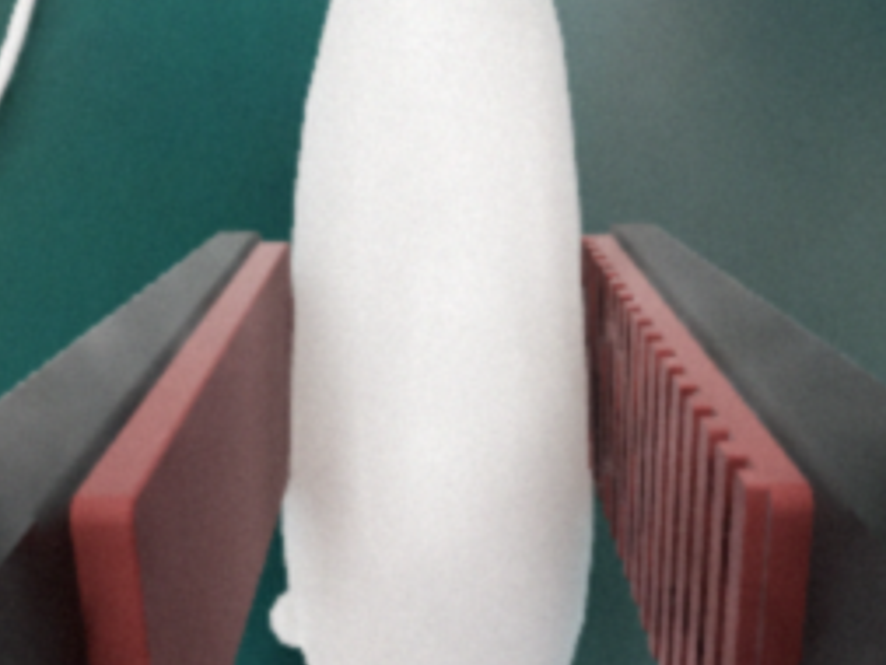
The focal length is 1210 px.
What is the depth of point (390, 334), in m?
0.100
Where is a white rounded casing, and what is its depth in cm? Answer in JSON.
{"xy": [439, 264], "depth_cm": 10.3}
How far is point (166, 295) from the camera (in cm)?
9.5
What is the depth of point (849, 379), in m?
0.070
